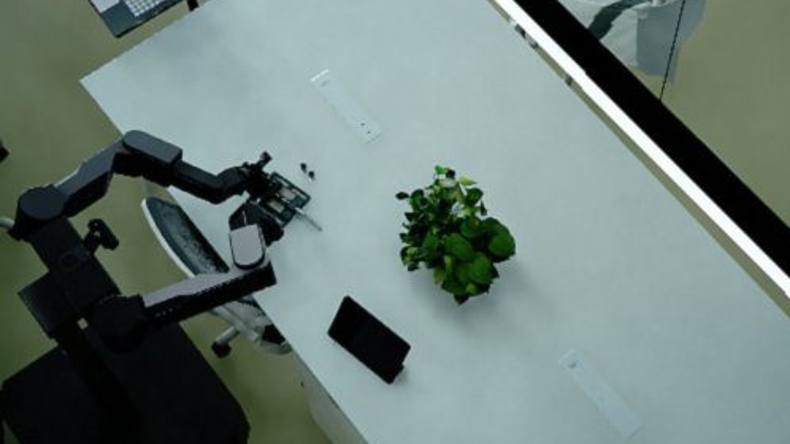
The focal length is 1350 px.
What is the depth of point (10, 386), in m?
4.326
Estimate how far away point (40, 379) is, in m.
4.338
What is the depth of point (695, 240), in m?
4.083
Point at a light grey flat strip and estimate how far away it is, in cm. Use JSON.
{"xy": [335, 91], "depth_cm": 429.5}
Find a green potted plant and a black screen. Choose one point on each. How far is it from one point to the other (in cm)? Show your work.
Green potted plant: pixel (471, 240), depth ≈ 382.7 cm
Black screen: pixel (386, 343), depth ≈ 380.1 cm
Offset in the image plane ≈ 37.5 cm
Depth offset = 382.7 − 380.1 = 2.6 cm
Total distance = √(offset in the image plane² + depth offset²) = √(37.5² + 2.6²) = 37.6 cm
